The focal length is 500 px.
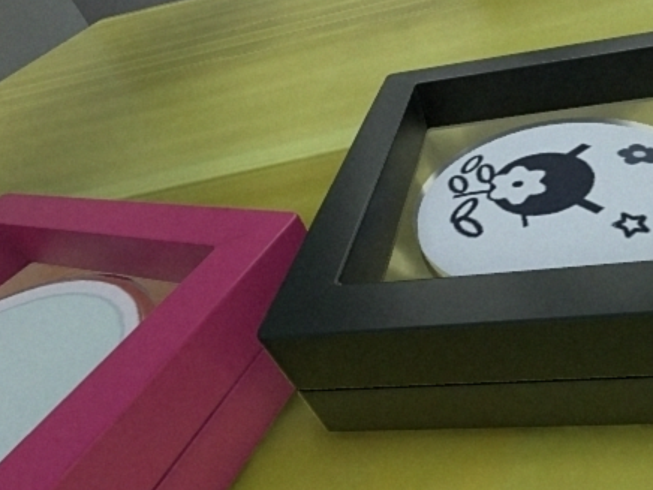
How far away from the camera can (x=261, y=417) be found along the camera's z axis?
6.8 centimetres

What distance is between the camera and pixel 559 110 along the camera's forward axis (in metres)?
0.086

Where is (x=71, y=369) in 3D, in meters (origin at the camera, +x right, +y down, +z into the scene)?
(-0.030, 0.016, 0.075)

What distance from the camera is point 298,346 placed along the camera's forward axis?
5.3cm

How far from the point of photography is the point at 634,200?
57 millimetres

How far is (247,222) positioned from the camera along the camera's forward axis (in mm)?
74

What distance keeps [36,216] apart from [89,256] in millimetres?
12

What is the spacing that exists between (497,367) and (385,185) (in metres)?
0.035

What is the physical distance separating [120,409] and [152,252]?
1.26 inches

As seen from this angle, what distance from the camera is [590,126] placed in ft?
0.244

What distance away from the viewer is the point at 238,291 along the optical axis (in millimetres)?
64

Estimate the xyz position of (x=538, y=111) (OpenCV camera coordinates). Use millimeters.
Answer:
(40, -25, 88)

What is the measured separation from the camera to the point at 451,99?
9.3 cm

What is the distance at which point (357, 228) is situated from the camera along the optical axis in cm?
6.3

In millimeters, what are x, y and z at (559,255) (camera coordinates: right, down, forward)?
(29, 1, 55)

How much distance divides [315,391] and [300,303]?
1.1cm

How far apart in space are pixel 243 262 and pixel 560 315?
3.9cm
